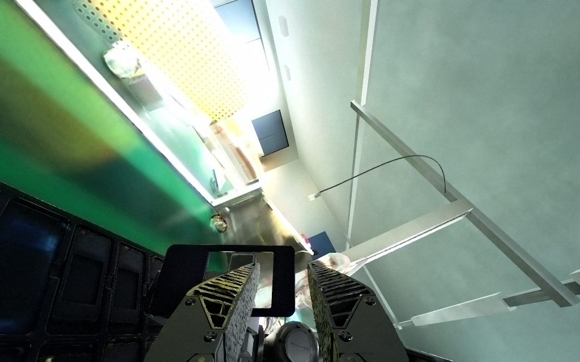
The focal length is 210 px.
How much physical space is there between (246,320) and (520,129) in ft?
6.414

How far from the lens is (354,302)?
0.098 meters

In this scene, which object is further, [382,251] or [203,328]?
[382,251]

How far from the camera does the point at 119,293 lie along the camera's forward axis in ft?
0.970

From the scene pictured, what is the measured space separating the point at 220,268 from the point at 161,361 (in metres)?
0.762

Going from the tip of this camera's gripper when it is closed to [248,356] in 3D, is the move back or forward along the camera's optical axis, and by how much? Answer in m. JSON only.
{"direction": "forward", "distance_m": 0.107}

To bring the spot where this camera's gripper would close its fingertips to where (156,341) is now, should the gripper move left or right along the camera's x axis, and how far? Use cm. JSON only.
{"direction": "left", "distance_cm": 4.3}

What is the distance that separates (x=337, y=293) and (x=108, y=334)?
0.310 metres

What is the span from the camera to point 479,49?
1372 millimetres

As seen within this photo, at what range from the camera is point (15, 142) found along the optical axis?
10.85 inches

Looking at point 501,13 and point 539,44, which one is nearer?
point 539,44

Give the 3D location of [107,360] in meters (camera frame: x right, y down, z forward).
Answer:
(-0.210, 0.206, 0.243)

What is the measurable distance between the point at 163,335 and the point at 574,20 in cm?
181.0

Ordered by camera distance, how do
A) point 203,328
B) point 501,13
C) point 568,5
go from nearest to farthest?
point 203,328 → point 568,5 → point 501,13

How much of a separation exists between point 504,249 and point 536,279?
0.099 m

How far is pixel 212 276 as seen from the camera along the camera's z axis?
17.3 cm

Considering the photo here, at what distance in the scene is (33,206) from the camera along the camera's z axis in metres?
0.234

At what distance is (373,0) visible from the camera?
33.10 inches

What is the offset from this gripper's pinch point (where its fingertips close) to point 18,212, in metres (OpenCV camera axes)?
(-0.279, -0.029, 0.071)

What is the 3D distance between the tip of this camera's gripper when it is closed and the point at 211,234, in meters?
0.730

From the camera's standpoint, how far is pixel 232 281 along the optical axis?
113mm

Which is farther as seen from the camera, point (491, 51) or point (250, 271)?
point (491, 51)

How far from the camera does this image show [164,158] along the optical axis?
67.7 centimetres

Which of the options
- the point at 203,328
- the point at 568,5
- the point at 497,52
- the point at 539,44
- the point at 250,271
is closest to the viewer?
the point at 203,328

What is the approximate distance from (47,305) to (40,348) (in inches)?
1.42

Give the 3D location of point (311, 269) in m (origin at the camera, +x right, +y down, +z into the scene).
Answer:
(0.013, 0.055, 0.131)

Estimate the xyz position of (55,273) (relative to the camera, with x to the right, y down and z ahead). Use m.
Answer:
(-0.253, 0.100, 0.228)
